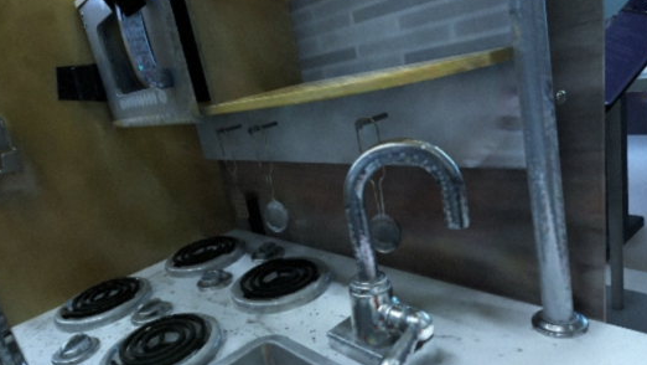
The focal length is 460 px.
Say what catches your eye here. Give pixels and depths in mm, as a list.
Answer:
- tap lever (391,363): 351 mm
- microwave door (136,49): 443 mm
- faucet (417,154): 352 mm
- hanging utensil (381,222): 489 mm

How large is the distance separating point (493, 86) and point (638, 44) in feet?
2.529

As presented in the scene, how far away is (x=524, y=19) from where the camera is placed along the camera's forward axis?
13.08 inches

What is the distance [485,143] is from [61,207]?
1.953 feet

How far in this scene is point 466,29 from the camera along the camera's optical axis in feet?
1.270

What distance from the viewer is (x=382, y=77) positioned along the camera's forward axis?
12.91 inches

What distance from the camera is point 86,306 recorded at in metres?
0.609

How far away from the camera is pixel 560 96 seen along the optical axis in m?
0.352

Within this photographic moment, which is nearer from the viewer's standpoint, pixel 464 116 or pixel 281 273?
pixel 464 116

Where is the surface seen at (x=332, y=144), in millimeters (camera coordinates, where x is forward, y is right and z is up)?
(552, 11, 45)

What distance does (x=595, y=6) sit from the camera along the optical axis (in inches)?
13.40

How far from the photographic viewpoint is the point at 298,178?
2.196 ft

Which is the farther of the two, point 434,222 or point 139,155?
point 139,155

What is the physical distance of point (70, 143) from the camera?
0.666 metres

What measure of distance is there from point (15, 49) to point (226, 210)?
410 millimetres

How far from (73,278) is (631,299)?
1.359 m

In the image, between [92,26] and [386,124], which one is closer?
[386,124]

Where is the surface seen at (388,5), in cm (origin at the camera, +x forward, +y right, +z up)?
(43.5, 6.1, 16.5)
